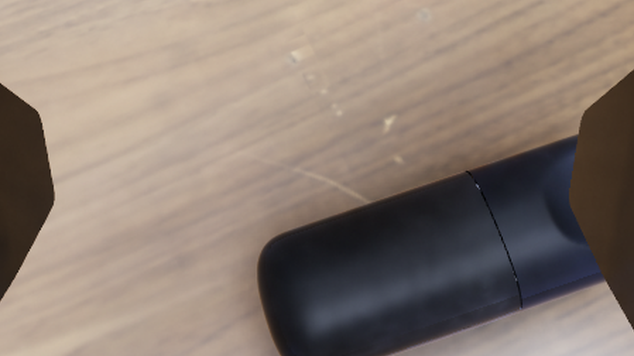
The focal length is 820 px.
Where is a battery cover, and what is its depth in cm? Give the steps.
Position in the image: (322, 276)
Edge pixels: (264, 317), (500, 237)
Span in pixels = √((500 - 264)² + (317 - 237)²) = 249 px
Actual span ≈ 6.7 cm
Depth = focal length · actual span / span in pixels = 820 · 6.7 / 249 = 22.1 cm
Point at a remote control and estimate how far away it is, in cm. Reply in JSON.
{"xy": [528, 178], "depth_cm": 22.6}
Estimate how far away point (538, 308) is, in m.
0.23
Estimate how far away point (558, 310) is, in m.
0.23
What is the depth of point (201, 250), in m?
0.24
